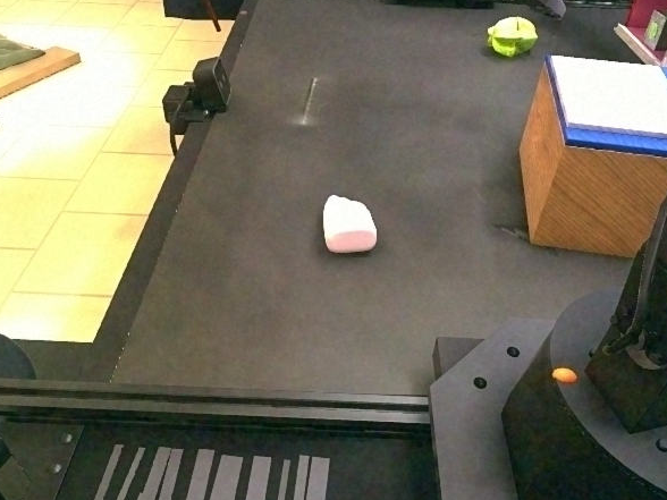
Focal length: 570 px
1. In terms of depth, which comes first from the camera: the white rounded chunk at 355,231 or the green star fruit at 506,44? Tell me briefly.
The white rounded chunk sits closer.
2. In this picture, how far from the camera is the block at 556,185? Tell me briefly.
467 millimeters from the camera.
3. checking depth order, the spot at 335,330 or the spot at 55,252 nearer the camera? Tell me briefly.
The spot at 335,330, it seems.
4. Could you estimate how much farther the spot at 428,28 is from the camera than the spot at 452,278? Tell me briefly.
The spot at 428,28 is 429 millimeters farther back.
